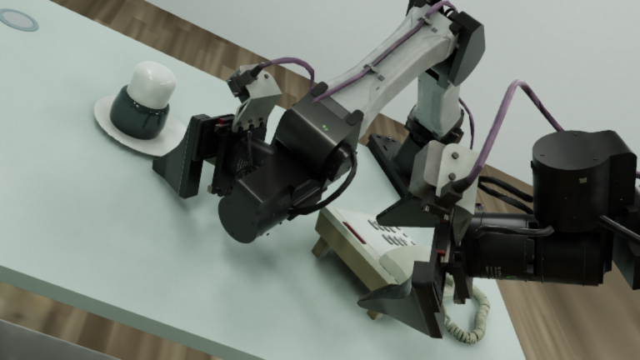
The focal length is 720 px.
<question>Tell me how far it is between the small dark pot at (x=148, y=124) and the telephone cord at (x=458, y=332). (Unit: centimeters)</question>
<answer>48.2</answer>
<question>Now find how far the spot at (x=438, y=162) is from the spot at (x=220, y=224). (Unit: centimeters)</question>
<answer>39.3</answer>
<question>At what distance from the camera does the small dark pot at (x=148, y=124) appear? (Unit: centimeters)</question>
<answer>92.4</answer>
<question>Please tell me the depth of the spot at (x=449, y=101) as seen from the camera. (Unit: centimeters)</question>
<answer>104.8</answer>
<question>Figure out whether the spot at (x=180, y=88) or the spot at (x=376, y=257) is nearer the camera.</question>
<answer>spot at (x=376, y=257)</answer>
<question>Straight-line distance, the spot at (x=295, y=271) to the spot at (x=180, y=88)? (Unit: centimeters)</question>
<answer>39.5</answer>
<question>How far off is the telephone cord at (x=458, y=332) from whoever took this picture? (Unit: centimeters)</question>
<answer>93.9</answer>
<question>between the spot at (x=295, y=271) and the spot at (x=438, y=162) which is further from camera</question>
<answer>spot at (x=295, y=271)</answer>
